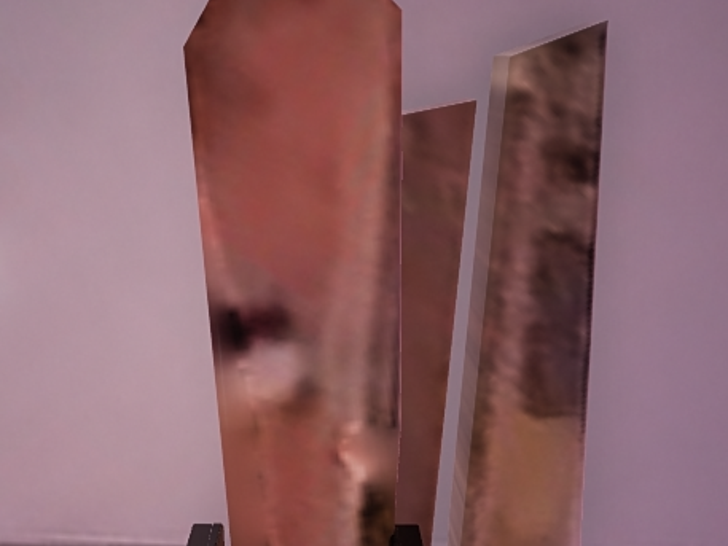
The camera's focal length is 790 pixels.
The long mottled brown bar located at column 521, row 177 sits 0.182 metres from the camera.
The reddish-brown metal plate located at column 322, row 513 lies at roughly 0.169 metres from the camera.
The distance of the point at column 233, row 328 from the reddish-brown metal plate located at column 322, row 513 is about 0.045 metres.
